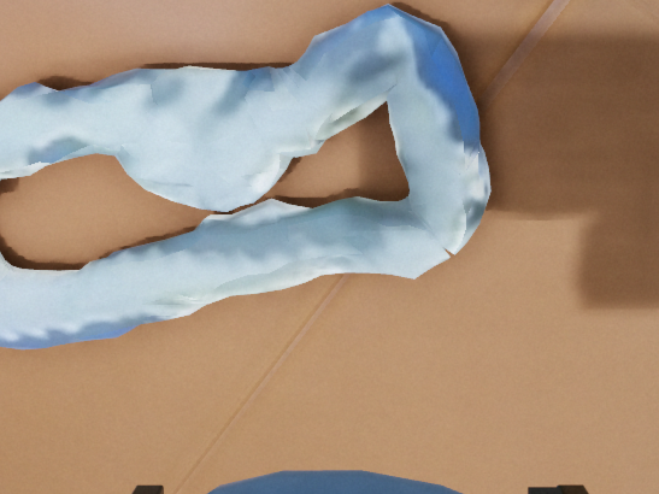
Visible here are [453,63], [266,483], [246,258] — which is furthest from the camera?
[246,258]

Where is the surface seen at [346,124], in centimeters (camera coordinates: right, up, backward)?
(0.5, 3.5, -31.2)

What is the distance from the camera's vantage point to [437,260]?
1.078ft

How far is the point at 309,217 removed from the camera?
328 millimetres

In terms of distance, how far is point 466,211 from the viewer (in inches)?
12.40

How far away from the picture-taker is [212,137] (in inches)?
12.07

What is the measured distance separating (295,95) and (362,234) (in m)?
0.045

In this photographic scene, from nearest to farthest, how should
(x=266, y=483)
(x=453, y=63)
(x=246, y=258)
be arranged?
(x=266, y=483) → (x=453, y=63) → (x=246, y=258)

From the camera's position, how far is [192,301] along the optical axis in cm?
33.4

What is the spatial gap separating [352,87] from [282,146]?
0.087 feet

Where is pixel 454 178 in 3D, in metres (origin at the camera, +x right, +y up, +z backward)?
(0.036, 0.020, -0.316)

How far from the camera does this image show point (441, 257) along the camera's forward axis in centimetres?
32.6

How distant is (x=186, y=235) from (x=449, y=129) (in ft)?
0.287

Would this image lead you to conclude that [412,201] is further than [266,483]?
Yes

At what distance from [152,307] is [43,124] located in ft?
0.211

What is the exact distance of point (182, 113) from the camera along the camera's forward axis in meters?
0.307

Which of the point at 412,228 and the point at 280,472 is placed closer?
the point at 280,472

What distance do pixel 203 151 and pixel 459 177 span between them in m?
0.073

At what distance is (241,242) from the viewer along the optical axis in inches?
12.97

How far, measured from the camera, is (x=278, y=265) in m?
0.328

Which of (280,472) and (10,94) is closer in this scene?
(280,472)

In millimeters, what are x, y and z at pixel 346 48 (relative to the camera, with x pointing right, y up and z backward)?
(5, 54, -303)

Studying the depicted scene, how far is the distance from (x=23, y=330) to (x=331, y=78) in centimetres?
12.5
